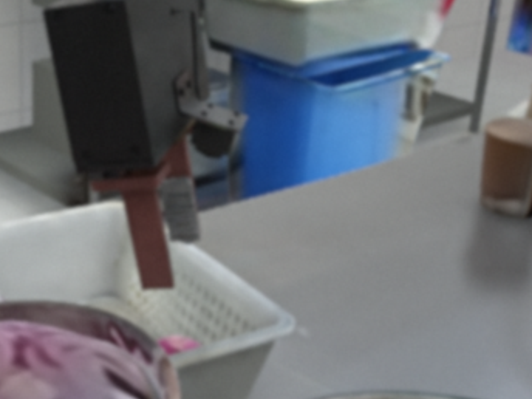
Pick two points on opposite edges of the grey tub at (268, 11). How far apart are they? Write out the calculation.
Real size ≈ 69.5 cm
Opposite edges: (205, 30), (454, 4)
Size in pixels = √((454 − 205)² + (30 − 4)²) = 250 px
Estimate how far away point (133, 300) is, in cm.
75.9
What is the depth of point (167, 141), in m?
0.534
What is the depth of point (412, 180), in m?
1.056
